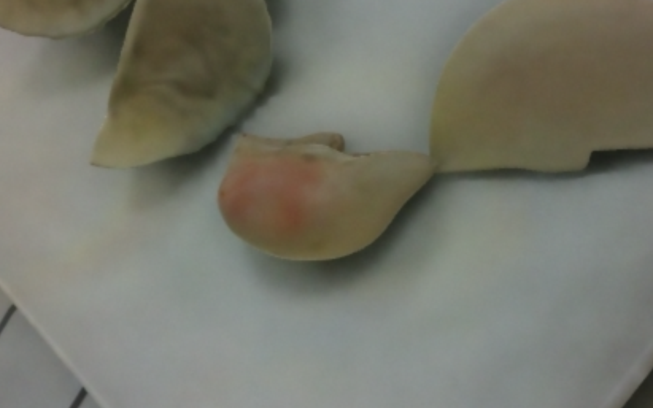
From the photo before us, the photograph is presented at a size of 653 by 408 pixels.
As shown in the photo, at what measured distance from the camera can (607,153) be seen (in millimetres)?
89

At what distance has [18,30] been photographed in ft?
0.443

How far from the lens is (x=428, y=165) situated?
0.096 metres

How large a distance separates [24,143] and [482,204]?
5.37 inches

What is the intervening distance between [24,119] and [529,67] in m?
0.148

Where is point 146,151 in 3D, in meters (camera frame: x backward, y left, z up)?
(-0.119, 0.043, 0.012)

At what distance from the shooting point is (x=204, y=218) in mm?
122

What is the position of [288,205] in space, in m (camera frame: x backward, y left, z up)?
(-0.090, 0.007, 0.000)

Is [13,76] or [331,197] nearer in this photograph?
[331,197]

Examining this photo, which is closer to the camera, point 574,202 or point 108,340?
point 574,202

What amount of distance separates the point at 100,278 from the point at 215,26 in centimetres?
6.9

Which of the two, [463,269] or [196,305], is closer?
[463,269]

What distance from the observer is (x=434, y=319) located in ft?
0.305

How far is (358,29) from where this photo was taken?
0.376 ft

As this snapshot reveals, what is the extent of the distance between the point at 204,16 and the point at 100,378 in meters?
0.081

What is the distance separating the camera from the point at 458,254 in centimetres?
9.6

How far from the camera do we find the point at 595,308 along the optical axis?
77 millimetres
